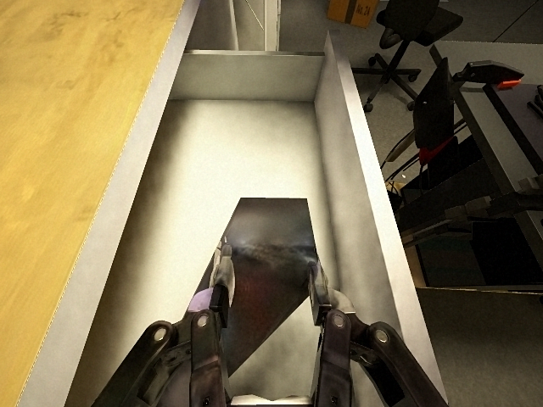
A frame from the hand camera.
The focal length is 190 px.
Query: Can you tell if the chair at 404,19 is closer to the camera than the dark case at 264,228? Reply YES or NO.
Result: NO
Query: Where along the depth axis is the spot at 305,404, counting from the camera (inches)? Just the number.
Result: 2.8
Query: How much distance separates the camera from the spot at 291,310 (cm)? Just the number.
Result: 12.7
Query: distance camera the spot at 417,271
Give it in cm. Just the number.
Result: 85.6
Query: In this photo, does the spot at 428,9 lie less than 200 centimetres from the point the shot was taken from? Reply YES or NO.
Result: YES
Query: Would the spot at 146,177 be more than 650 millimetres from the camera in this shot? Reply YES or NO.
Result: NO
